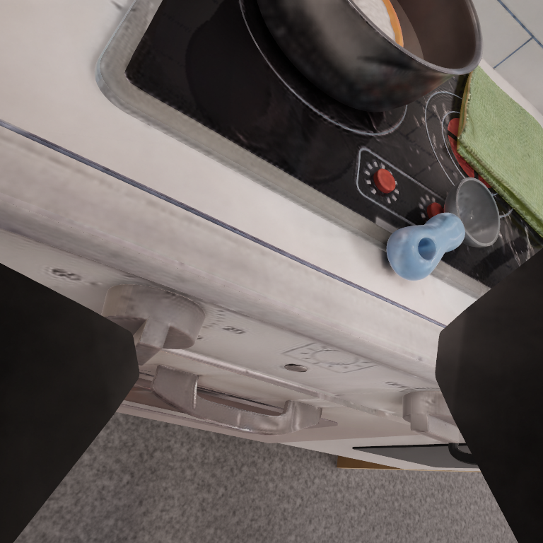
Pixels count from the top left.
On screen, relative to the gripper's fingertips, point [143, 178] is higher.
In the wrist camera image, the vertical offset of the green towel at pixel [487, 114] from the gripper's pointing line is 5.1 cm up.
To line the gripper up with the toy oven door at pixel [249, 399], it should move 4.8 cm to the left and 15.8 cm down.
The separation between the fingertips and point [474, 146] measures 21.6 cm.
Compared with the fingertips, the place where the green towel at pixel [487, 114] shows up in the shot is higher.
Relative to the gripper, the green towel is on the right.
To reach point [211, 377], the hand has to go left.
